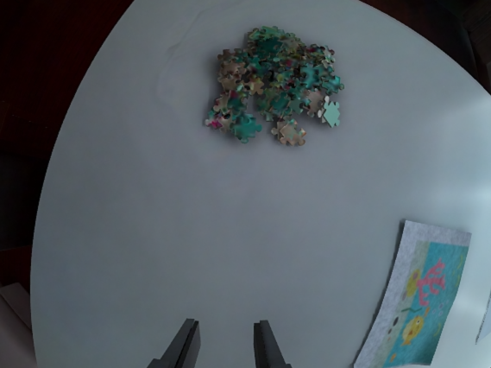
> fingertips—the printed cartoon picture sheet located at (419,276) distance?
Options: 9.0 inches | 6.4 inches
6.4 inches
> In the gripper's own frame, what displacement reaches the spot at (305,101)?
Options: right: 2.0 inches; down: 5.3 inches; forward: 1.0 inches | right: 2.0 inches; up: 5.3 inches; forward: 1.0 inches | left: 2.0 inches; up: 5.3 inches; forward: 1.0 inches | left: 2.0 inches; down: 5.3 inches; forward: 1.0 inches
right: 2.0 inches; up: 5.3 inches; forward: 1.0 inches
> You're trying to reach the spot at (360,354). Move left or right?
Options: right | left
right
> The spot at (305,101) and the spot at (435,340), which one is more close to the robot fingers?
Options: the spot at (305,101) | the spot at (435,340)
the spot at (305,101)
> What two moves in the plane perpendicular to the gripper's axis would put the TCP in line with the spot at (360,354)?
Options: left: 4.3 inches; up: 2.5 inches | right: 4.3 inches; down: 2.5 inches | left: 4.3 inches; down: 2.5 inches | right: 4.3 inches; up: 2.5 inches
right: 4.3 inches; down: 2.5 inches
